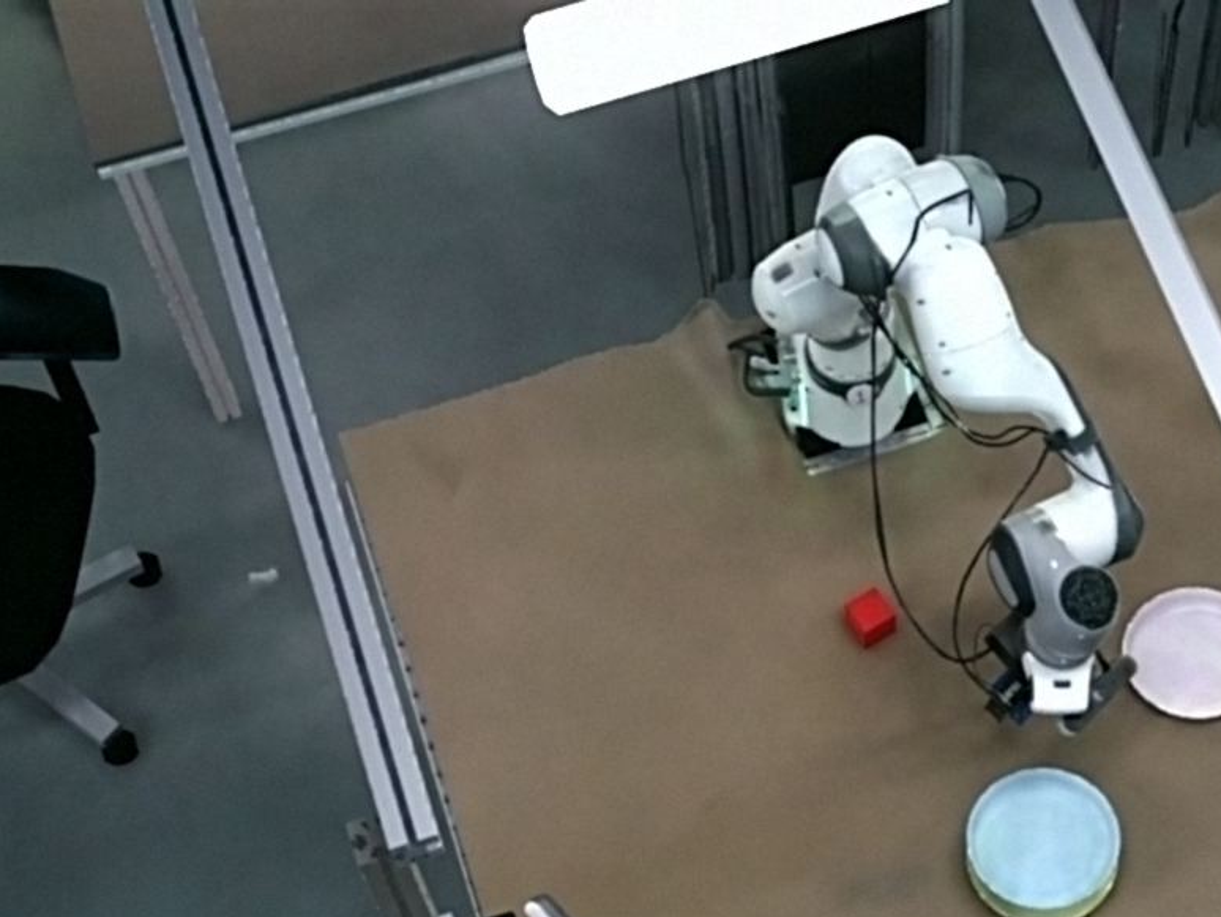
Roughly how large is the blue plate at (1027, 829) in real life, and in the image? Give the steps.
True span: about 18.7 cm
Opposite edges: (967, 838), (1120, 838)
Apparent span = 1120 - 967 = 153 px
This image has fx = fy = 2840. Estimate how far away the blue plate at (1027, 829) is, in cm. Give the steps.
Depth = focal length * true span / apparent span = 2840 * 18.7 / 153 = 347.1 cm
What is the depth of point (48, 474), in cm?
416.5
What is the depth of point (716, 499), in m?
3.779
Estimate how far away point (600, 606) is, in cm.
372.3
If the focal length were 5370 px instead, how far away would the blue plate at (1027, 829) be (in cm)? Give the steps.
Depth = focal length * true span / apparent span = 5370 * 18.7 / 153 = 656.3 cm
